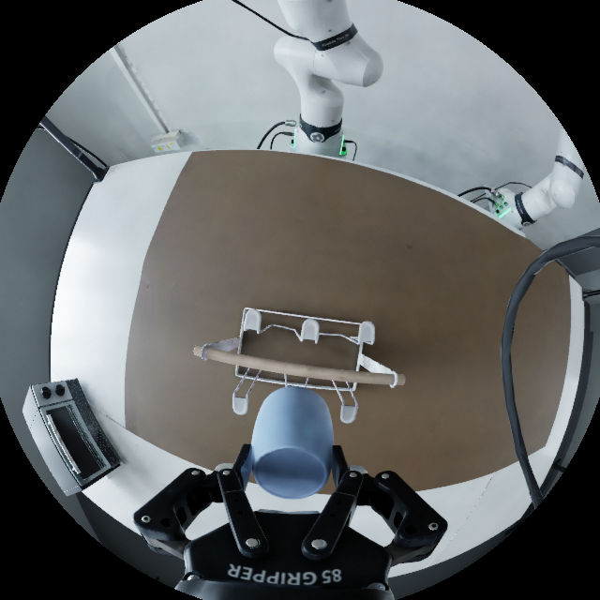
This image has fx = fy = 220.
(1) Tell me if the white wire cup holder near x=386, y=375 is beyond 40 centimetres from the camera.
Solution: No
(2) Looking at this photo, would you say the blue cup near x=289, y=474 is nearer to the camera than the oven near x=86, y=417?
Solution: Yes
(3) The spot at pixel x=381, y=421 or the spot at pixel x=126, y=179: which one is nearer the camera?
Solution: The spot at pixel x=381, y=421
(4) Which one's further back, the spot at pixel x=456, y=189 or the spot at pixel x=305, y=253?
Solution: The spot at pixel x=456, y=189
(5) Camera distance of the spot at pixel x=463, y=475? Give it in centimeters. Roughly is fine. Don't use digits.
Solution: Thirty-four centimetres
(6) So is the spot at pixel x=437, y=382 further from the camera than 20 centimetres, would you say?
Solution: Yes
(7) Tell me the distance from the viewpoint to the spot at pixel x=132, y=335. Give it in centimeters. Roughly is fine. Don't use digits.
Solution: Forty centimetres
